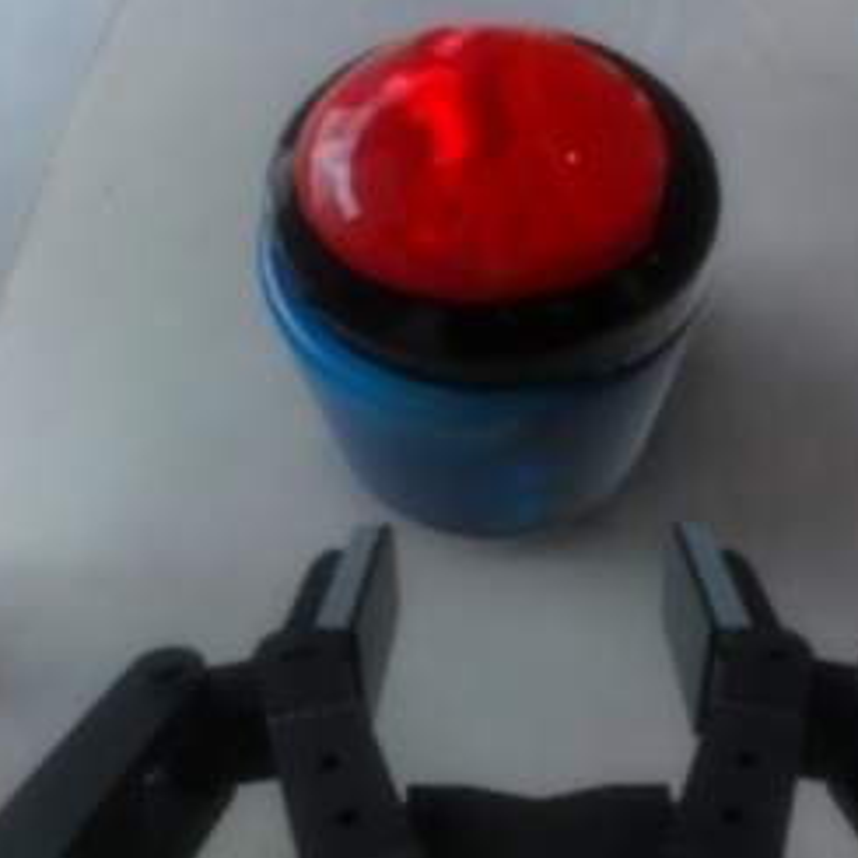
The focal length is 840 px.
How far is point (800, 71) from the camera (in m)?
0.32
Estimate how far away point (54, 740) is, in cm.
22.4
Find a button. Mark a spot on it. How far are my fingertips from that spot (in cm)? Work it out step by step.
Where the fingertips would meet: at (530, 576), depth ~ 15.7 cm
Button: at (579, 225), depth ~ 15.1 cm
Ahead = object depth - fingertip depth = 15.1 - 15.7 = -0.6 cm
Right of the fingertips ~ 0.9 cm
Down from the fingertips ~ -6.6 cm
Distance = sqrt(ahead**2 + right**2 + down**2) = sqrt((-0.6)**2 + 0.9**2 + (-6.6)**2) = 6.7 cm
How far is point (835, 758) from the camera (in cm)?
11.3
